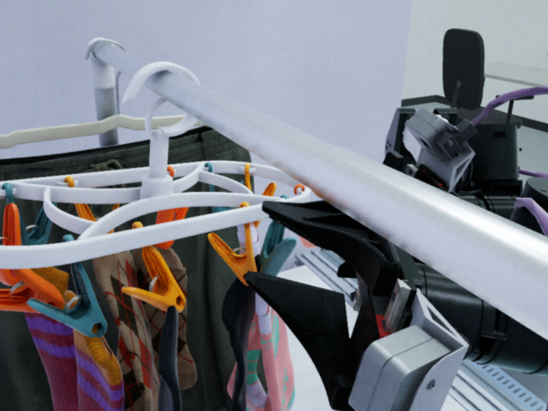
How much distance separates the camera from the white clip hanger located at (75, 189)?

36.5 centimetres

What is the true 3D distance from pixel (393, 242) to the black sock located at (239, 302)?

28.2 centimetres

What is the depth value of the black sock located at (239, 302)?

41.2 centimetres

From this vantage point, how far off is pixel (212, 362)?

74.9 centimetres

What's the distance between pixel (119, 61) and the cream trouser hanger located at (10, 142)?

16.9 centimetres

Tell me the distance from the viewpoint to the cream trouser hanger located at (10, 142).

51.3 centimetres

